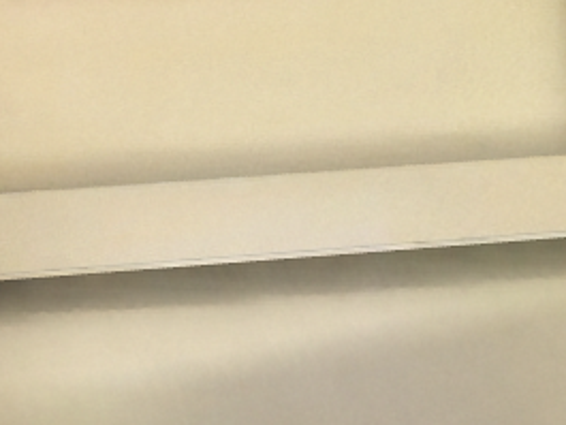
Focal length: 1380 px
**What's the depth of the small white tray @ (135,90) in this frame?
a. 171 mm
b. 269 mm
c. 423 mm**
c

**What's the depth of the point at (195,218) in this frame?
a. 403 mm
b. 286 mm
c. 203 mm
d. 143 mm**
a

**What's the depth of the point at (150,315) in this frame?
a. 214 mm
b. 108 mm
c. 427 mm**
c

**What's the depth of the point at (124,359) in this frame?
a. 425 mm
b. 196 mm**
a

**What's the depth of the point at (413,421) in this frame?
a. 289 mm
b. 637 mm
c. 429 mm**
c

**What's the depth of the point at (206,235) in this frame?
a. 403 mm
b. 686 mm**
a

